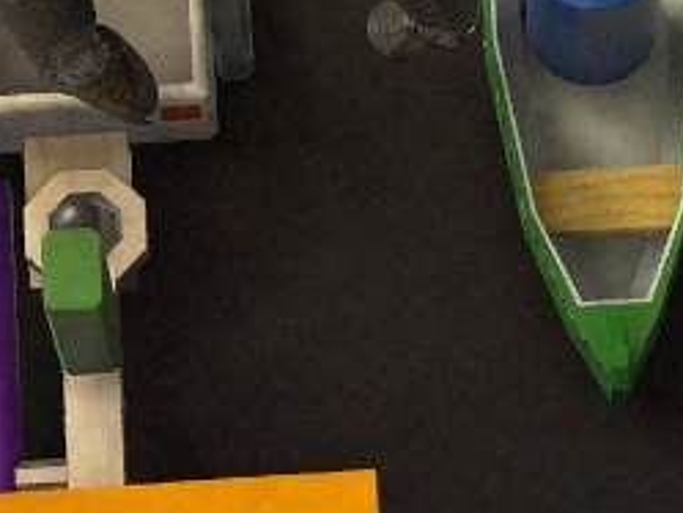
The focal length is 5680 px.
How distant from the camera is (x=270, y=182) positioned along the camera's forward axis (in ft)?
4.70

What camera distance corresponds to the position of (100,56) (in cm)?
133.5

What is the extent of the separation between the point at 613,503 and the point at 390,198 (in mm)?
97

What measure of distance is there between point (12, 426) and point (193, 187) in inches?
3.48

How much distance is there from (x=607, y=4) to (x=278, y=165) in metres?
0.10

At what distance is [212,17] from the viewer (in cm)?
141.0

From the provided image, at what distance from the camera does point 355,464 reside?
140.9 centimetres

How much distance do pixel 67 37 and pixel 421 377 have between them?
0.15 meters

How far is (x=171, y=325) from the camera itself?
142.2 cm

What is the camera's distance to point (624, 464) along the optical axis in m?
1.41

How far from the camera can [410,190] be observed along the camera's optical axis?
1.43 meters

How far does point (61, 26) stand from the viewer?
1324 millimetres

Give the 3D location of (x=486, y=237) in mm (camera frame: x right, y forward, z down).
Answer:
(37, 1426, -5)

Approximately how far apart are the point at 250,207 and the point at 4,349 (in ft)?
0.27

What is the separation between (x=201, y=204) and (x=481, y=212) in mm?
71

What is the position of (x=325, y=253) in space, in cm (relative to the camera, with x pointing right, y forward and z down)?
(-0.4, 142.6, -0.1)

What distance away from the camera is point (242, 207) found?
143.0 cm

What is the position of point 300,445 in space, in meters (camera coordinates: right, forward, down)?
(-0.010, 1.411, 0.047)
